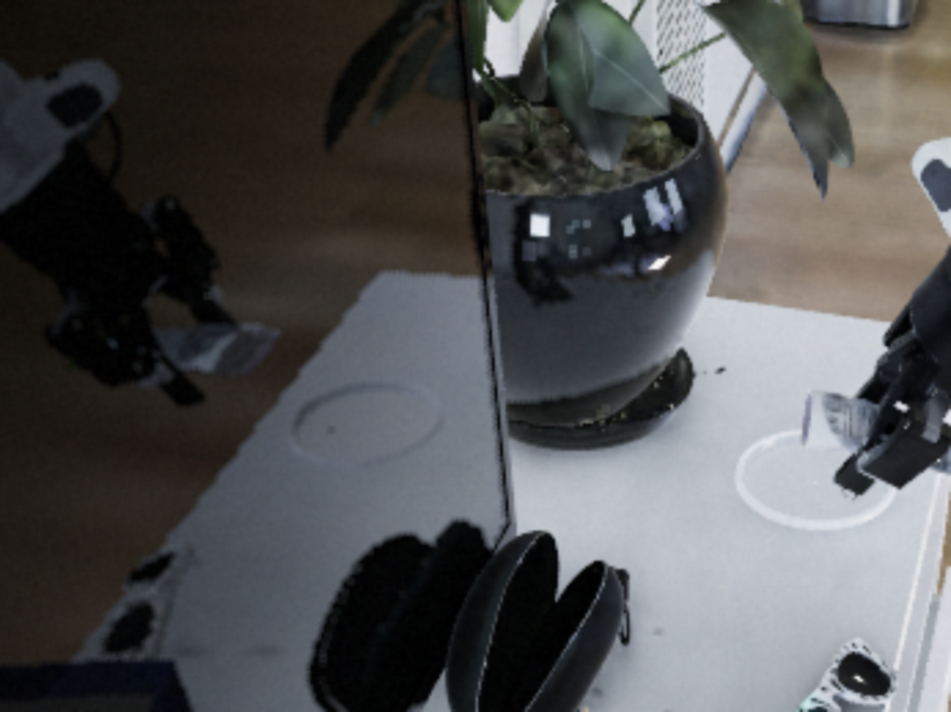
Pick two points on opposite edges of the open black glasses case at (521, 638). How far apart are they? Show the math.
Actual size ≈ 9.1 cm
Edge pixels: (462, 608), (597, 676)
Apparent size = sqrt((597 - 462)^2 + (676 - 608)^2) = 151 px
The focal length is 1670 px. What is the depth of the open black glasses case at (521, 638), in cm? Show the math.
Depth = focal length * actual size / apparent size = 1670 * 9.1 / 151 = 100.6 cm
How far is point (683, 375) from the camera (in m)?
1.318
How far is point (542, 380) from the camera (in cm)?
119.4
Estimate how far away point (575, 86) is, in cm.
107.1
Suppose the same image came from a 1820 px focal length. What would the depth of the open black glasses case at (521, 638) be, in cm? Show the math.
Depth = focal length * actual size / apparent size = 1820 * 9.1 / 151 = 109.7 cm
